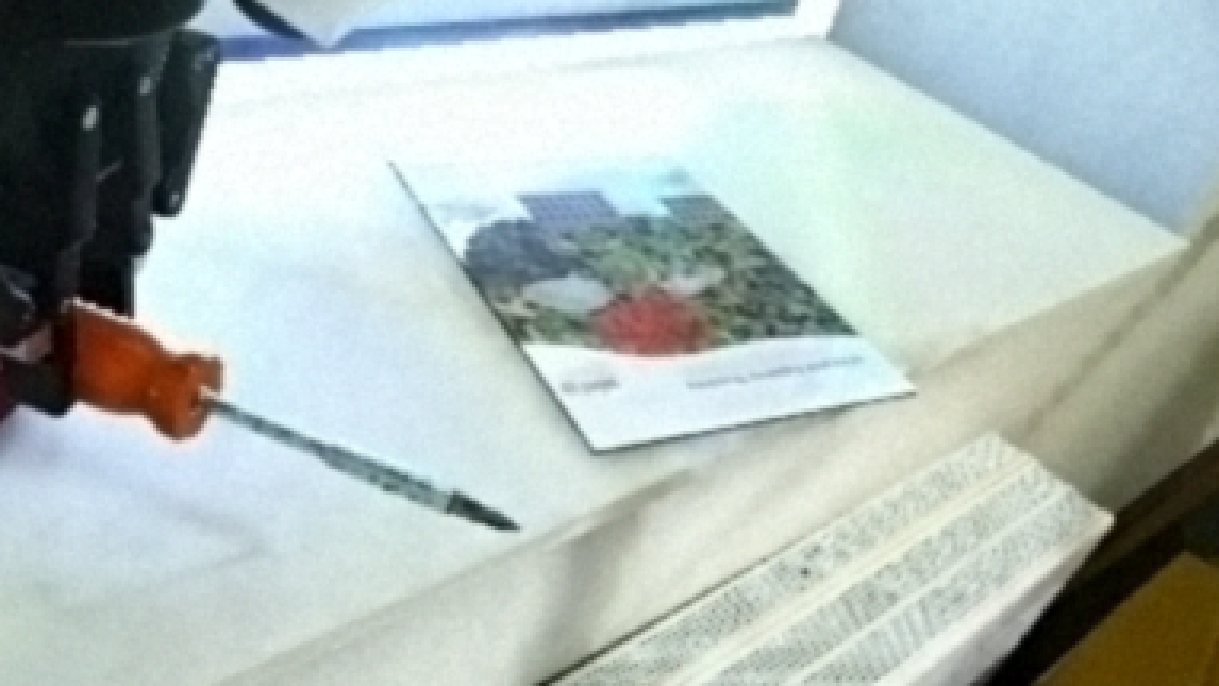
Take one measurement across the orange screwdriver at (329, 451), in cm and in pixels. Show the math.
Physical size ≈ 14.3 cm
Endpoints: (76, 350), (519, 527)
Apparent size = √((519 − 76)² + (527 − 350)²) = 477 px
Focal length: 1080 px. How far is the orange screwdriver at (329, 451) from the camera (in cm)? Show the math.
Depth = focal length × physical size / apparent size = 1080 × 14.3 / 477 = 32.4 cm
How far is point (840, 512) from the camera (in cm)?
77.5
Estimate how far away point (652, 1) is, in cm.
90.0
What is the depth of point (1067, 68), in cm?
91.9
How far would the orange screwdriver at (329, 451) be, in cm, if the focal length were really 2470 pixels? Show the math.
Depth = focal length × physical size / apparent size = 2470 × 14.3 / 477 = 74.0 cm
